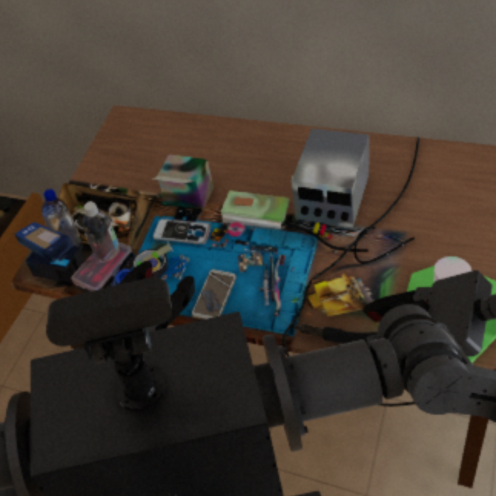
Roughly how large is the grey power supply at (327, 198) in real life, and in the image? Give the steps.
Actual size ≈ 28.9 cm
Edge pixels: (323, 236), (335, 130)
Apparent size = √((335 − 323)² + (236 − 130)²) = 107 px
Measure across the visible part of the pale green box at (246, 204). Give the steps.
Actual size ≈ 17.3 cm
Edge pixels: (224, 202), (286, 209)
Apparent size = √((286 − 224)² + (209 − 202)²) = 62 px
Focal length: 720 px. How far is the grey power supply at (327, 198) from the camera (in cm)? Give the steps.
Depth = focal length × actual size ÷ apparent size = 720 × 28.9 ÷ 107 = 194.5 cm
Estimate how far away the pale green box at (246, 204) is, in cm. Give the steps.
Depth = focal length × actual size ÷ apparent size = 720 × 17.3 ÷ 62 = 200.9 cm
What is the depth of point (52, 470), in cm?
93.8
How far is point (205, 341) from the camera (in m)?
1.03
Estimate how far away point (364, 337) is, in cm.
161.2
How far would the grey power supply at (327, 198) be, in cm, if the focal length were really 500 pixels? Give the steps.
Depth = focal length × actual size ÷ apparent size = 500 × 28.9 ÷ 107 = 135.0 cm
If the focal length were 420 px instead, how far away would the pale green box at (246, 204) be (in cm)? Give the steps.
Depth = focal length × actual size ÷ apparent size = 420 × 17.3 ÷ 62 = 117.2 cm
